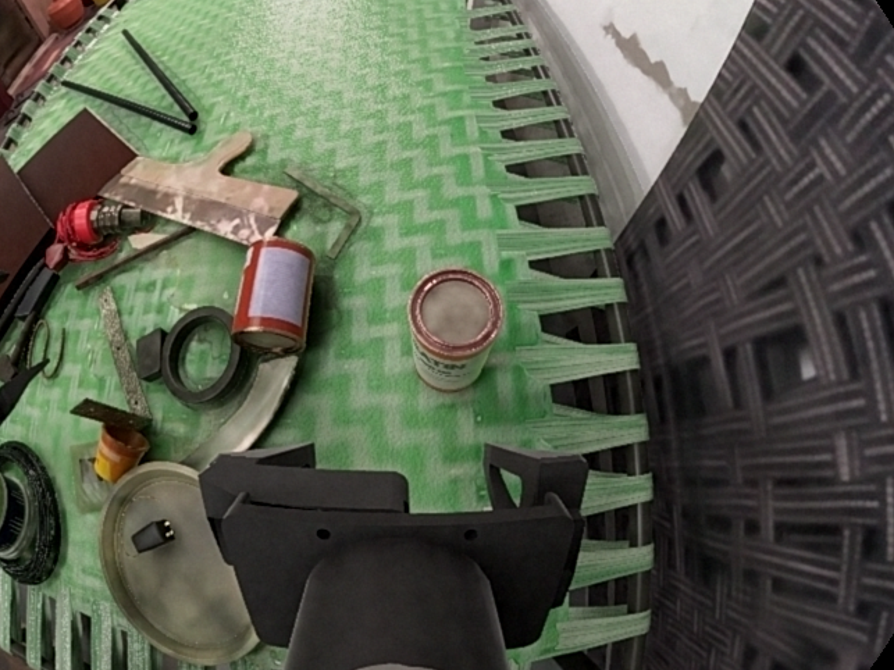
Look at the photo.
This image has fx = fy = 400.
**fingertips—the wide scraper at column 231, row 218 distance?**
38.3 centimeters

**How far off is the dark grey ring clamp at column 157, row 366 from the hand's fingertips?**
32.8 centimeters

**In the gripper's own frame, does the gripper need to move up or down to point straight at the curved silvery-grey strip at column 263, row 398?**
down

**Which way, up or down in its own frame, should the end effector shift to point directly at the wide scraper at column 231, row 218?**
up

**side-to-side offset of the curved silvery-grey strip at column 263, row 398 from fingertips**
13.7 centimeters to the left

